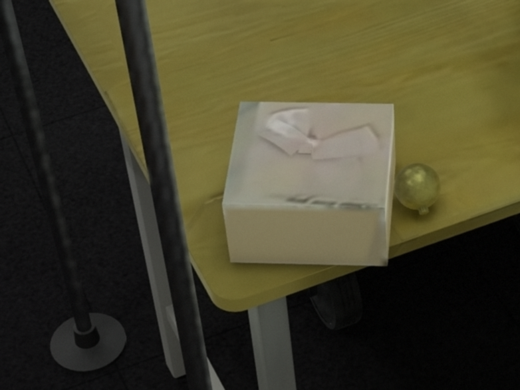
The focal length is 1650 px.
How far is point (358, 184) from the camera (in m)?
1.654
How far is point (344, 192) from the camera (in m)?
1.647
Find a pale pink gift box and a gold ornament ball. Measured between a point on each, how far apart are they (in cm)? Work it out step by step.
Pale pink gift box: pixel (334, 187), depth ≈ 165.3 cm
Gold ornament ball: pixel (418, 190), depth ≈ 171.1 cm
Offset in the image plane ≈ 8.7 cm
Depth offset = 171.1 − 165.3 = 5.8 cm
Straight-line distance = √(offset in the image plane² + depth offset²) = √(8.7² + 5.8²) = 10.5 cm
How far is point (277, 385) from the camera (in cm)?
188.1
